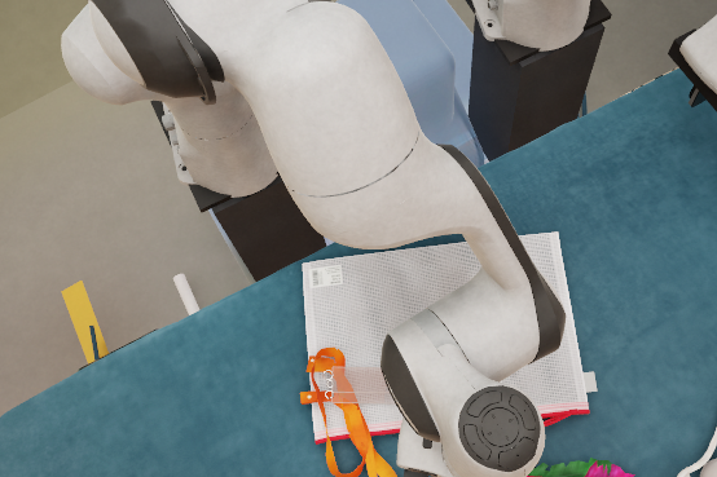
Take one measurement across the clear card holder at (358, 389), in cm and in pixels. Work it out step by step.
True size: about 4.6 cm
Edge pixels: (358, 403), (359, 367)
Size in the image = sqrt((359 - 358)^2 + (403 - 367)^2) = 36 px
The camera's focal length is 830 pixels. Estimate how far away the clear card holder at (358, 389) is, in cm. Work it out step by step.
Distance from the camera = focal length * true size / size in the image = 830 * 4.6 / 36 = 106.1 cm
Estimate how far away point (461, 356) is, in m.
0.737
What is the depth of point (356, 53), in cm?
54.1
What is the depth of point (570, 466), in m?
1.012
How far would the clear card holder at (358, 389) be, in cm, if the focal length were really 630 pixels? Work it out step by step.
Distance from the camera = focal length * true size / size in the image = 630 * 4.6 / 36 = 80.5 cm
